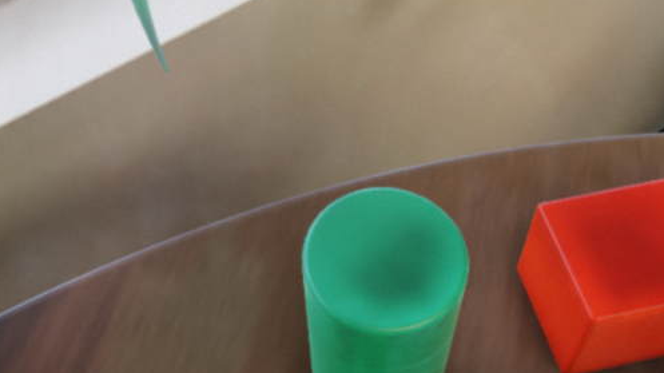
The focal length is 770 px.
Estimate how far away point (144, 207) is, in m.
0.654
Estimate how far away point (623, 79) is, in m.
1.114
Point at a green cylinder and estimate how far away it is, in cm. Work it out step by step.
Pixel: (393, 289)
Opposite edges: (304, 288), (464, 288)
Span in the image = 464 − 304 = 160 px
Real span ≈ 2.6 cm
Depth = focal length × real span / span in the image = 770 × 2.6 / 160 = 12.5 cm
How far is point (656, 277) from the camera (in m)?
0.158
